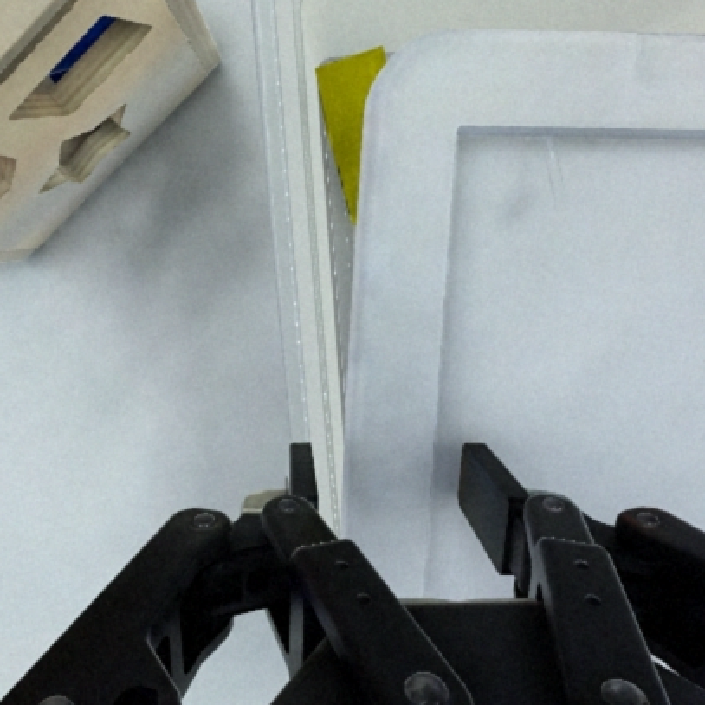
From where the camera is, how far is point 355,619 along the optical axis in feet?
0.27

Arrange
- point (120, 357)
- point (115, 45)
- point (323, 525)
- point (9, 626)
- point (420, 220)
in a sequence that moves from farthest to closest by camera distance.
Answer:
point (9, 626) → point (120, 357) → point (115, 45) → point (420, 220) → point (323, 525)

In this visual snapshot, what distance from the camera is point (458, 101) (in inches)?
5.75

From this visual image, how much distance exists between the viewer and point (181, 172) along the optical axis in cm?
26.2

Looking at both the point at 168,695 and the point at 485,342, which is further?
the point at 485,342

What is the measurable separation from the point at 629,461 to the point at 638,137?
98mm

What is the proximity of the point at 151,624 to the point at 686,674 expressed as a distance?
0.345 ft

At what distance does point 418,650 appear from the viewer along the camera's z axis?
7.7cm

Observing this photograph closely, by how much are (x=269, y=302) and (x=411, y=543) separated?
5.90 inches

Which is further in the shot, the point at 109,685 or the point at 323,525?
the point at 323,525

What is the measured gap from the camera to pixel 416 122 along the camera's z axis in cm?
14.6

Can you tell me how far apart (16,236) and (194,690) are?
0.931 ft

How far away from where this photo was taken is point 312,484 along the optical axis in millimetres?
137

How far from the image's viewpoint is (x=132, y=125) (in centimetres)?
23.0

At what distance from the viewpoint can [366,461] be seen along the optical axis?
0.548ft

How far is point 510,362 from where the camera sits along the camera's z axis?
0.560 feet

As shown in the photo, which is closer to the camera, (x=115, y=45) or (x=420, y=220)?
(x=420, y=220)

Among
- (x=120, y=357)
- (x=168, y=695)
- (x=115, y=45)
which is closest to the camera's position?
(x=168, y=695)

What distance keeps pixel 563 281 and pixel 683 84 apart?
58 mm

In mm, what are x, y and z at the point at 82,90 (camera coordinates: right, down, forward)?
(-92, -88, 178)

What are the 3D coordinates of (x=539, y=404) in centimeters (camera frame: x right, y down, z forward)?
(5.7, 1.6, 17.5)

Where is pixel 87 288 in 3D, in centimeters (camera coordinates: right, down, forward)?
(-13.6, -3.3, 27.0)

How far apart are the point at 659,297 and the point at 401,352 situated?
79 mm
